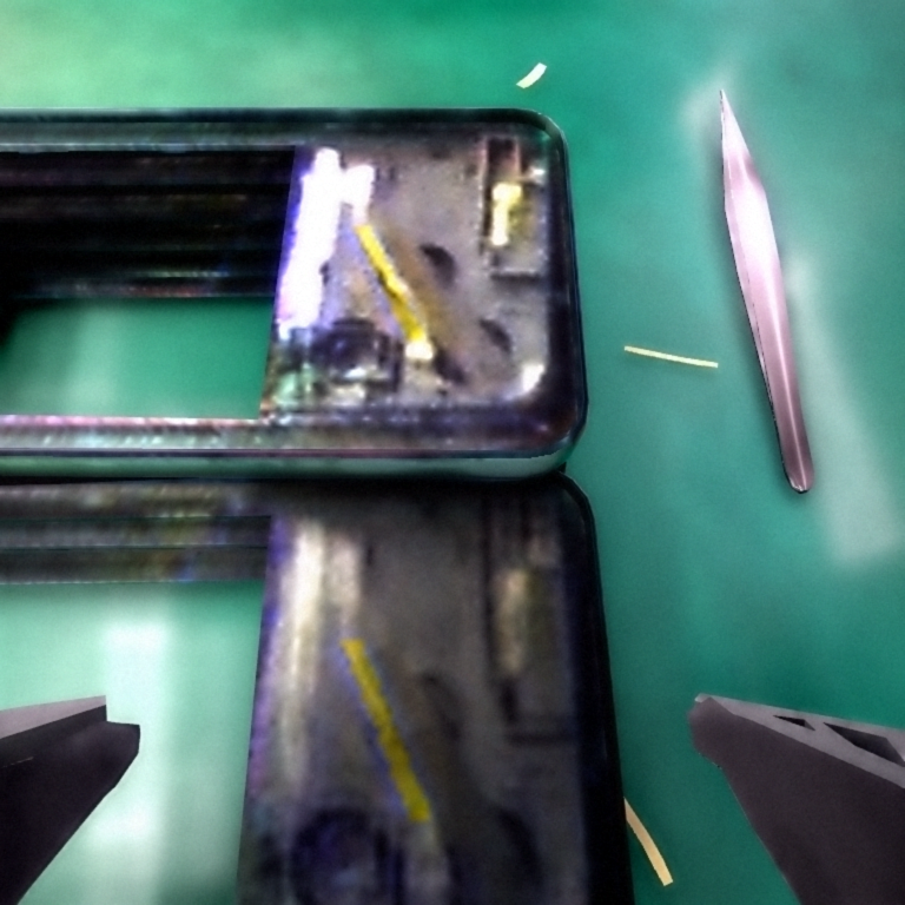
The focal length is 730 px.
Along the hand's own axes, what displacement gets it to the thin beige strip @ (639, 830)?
It's 4.3 cm to the right, 4.3 cm down and 5.0 cm forward.
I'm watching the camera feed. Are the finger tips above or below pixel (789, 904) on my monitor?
In the frame, the finger tips are above pixel (789, 904).
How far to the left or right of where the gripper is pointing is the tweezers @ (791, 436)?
Looks like 8.8 cm to the right.
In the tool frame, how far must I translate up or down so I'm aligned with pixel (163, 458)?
In the end effector's frame, the vertical correction needed to align with pixel (163, 458) is 3.2 cm up.
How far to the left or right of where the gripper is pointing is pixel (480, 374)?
Looks like 1.0 cm to the right.
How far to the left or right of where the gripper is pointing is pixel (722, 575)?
Looks like 6.8 cm to the right.
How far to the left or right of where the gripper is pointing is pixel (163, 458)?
Looks like 4.2 cm to the left.
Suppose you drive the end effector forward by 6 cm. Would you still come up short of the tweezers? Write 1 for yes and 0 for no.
1
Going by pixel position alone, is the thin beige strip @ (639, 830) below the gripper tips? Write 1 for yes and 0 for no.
1.
